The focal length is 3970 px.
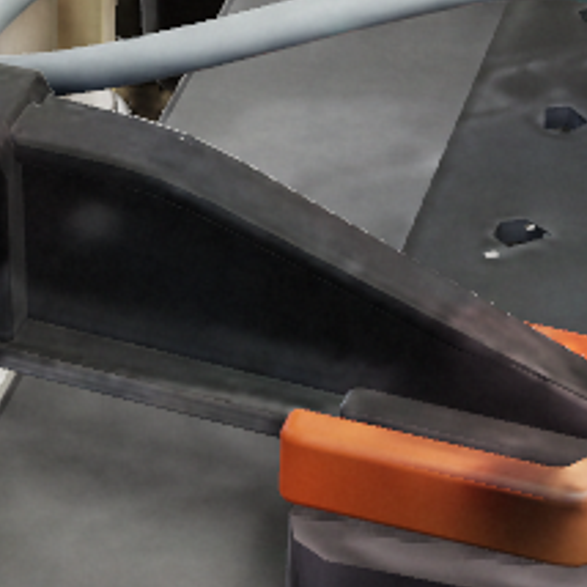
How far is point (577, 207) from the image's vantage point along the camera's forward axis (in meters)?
0.462

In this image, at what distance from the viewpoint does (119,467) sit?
440mm

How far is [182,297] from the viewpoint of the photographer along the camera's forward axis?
417mm

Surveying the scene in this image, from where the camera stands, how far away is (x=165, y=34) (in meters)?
0.419

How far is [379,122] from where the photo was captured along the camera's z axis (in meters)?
0.498

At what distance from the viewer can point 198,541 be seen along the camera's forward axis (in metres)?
0.430

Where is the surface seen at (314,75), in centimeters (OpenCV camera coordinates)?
(0.3, -2.8, 50.7)

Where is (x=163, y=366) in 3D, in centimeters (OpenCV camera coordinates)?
(-1.4, 0.8, 42.0)

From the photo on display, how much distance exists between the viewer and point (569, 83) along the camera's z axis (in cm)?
48.3

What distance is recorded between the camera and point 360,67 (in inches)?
20.02

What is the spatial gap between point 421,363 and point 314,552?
0.022 m

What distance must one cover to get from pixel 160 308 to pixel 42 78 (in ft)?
0.090

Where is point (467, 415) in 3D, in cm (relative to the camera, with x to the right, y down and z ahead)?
(1.8, 1.3, 41.3)

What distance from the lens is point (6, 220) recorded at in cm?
41.4
